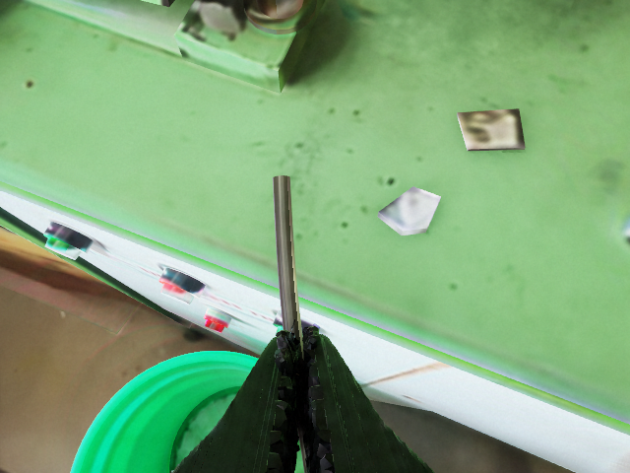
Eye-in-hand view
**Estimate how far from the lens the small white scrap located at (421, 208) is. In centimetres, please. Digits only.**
17.4

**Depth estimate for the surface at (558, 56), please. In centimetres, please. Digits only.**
19.5

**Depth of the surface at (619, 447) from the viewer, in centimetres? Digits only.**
27.5

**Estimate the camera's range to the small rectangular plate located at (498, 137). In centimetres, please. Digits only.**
18.2

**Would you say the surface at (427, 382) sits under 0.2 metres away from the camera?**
no

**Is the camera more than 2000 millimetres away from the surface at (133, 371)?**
no

